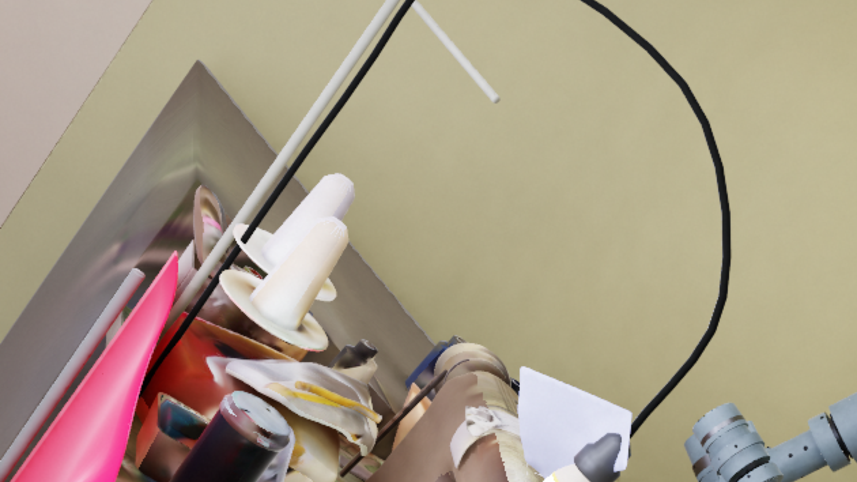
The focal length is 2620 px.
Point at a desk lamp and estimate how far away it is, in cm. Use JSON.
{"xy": [565, 440], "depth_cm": 241.9}
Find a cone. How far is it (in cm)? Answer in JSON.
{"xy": [276, 302], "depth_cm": 253.3}
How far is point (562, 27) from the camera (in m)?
3.477
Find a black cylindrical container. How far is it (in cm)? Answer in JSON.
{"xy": [219, 467], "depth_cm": 251.6}
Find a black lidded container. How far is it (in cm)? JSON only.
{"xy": [253, 410], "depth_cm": 252.7}
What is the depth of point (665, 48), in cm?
350.4
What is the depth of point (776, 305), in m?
3.669
